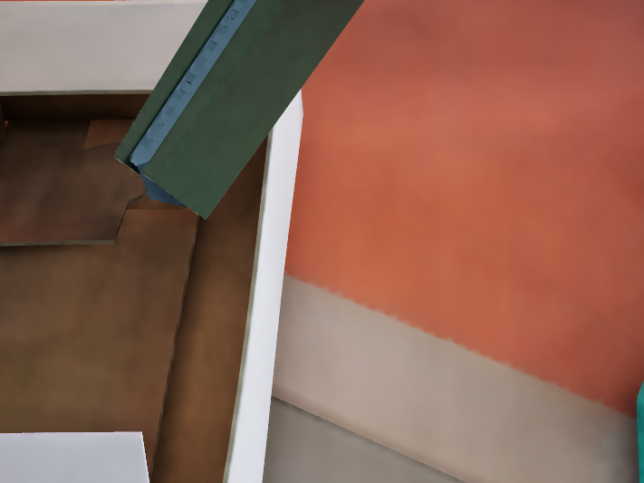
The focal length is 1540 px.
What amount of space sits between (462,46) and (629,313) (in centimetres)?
12.7

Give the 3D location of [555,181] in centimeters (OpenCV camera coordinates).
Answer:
(6.7, -1.7, 44.3)

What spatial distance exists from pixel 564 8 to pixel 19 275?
212 millimetres

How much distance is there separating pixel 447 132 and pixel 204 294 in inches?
4.22

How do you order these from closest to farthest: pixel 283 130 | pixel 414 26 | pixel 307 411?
pixel 307 411
pixel 283 130
pixel 414 26

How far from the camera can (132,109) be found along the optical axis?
1.477 ft

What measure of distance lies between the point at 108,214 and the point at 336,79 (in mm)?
100

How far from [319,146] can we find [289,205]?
45 millimetres

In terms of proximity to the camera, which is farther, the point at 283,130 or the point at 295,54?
the point at 283,130

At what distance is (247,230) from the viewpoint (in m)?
0.408

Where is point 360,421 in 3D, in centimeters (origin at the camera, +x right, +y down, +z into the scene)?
(0.9, 4.4, 37.2)

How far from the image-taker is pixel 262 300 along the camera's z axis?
34.7 centimetres

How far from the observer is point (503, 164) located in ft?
1.471

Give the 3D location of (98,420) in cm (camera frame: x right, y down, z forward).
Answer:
(-5.2, 4.1, 35.6)

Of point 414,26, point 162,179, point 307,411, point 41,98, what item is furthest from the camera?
point 414,26

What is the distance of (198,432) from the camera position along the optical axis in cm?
35.4

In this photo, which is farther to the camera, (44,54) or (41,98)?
(41,98)

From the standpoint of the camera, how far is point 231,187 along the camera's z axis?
0.423 meters

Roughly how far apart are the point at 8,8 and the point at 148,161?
0.432ft

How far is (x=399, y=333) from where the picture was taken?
0.395 m

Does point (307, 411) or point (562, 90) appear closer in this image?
point (307, 411)

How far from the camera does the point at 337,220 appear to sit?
42.8cm

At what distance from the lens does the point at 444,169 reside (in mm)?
446
